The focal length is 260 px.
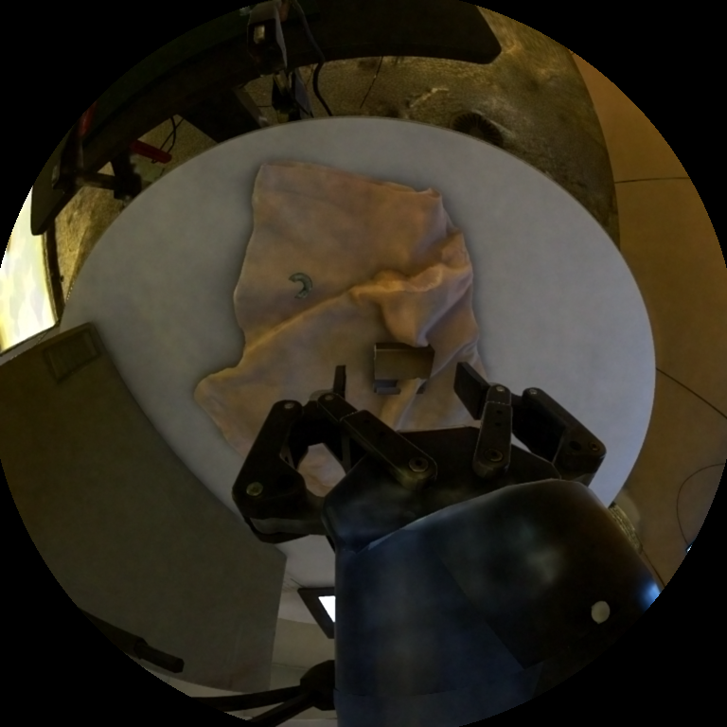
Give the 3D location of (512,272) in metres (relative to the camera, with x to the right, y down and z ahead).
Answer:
(0.127, -0.078, 0.186)

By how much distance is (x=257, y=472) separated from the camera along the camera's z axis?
0.237 feet

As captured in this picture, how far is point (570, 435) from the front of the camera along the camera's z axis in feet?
0.257

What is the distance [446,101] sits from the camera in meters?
0.580

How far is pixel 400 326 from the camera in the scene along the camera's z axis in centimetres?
18.0

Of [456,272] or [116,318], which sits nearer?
[456,272]

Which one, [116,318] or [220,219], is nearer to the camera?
[220,219]

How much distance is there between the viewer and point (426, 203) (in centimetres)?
14.3

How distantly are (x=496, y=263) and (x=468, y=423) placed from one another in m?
0.153

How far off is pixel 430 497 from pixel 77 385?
0.326 m

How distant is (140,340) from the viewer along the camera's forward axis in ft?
0.646

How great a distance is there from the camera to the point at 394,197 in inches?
5.86

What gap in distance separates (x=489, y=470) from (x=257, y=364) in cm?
17.7

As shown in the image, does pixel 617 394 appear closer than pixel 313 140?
No

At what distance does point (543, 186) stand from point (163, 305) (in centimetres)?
36.4

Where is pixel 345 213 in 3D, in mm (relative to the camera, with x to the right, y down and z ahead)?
(-13, -108, 165)

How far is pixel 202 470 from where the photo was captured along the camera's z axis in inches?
10.46
